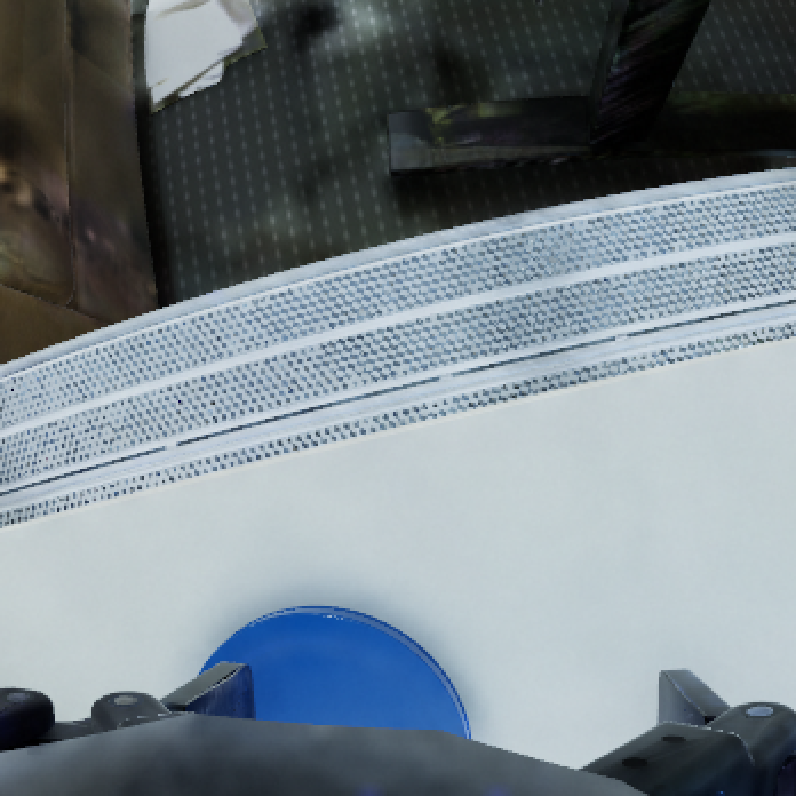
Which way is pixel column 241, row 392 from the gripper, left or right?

left

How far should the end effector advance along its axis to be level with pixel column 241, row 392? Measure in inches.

7.6

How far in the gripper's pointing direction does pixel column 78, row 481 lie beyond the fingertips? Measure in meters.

0.196

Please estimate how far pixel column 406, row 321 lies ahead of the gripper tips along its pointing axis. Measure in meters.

0.193

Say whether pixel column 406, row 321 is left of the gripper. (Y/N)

Y.

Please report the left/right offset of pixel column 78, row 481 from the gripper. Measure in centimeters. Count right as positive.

-22.1

